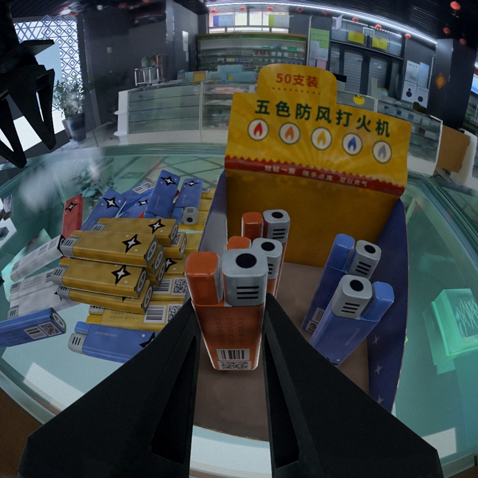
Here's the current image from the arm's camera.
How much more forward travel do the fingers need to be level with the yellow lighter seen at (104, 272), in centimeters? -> 5.3 centimetres
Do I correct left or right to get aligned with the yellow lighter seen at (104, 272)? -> Left
